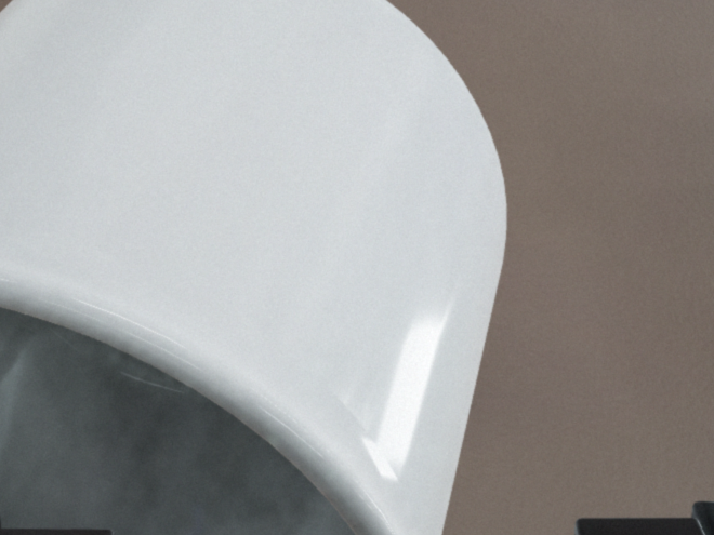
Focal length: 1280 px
which one closer to camera, the spot at 498,2 or the spot at 333,14? The spot at 333,14.
Would the spot at 115,358 be more than 5 inches from the camera in this shot? Yep.
How far back from the lens is the spot at 324,326, in inches? A rough figure will do. 5 inches.
How far does the camera sit from the spot at 392,66, in inches? A rough figure will do. 7 inches.
